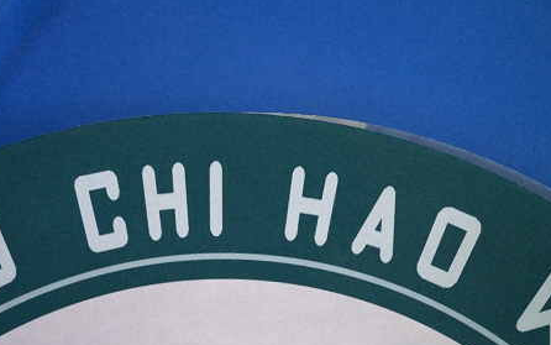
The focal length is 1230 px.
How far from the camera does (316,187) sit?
0.22 meters

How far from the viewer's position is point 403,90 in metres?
0.28

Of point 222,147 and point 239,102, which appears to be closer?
point 222,147

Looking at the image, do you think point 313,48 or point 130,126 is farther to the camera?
point 313,48

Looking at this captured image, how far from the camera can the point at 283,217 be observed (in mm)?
223

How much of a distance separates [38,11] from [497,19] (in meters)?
0.11

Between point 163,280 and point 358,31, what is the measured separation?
0.09 metres

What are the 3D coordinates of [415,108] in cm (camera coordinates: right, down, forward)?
(3.2, -1.5, 27.6)

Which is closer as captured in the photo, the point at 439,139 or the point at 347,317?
the point at 347,317

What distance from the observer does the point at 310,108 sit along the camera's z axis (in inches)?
10.77

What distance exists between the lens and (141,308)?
0.22 metres

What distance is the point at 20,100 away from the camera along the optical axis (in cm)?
26.7

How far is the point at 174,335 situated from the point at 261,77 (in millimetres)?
79

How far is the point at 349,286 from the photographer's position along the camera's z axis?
222 millimetres

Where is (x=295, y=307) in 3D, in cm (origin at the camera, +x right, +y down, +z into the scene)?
(0.4, 2.4, 22.1)

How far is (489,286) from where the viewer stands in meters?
0.22

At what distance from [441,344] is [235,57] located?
92mm

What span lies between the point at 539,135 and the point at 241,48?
0.231ft

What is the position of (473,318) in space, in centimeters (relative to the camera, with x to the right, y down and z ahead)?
(3.5, 2.6, 21.9)

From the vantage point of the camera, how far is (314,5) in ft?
0.95

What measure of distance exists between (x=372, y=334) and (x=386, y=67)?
0.270 feet
